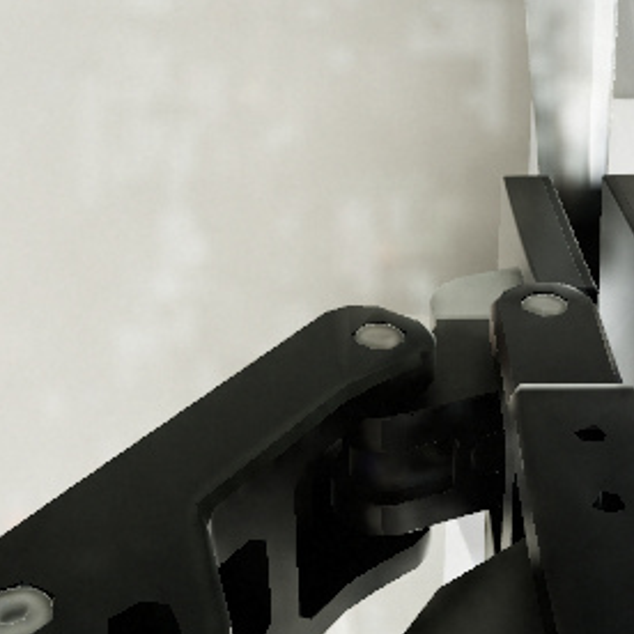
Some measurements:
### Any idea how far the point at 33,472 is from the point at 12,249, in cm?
~37.4 cm.

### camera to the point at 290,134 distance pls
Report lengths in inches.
~75.8 in.

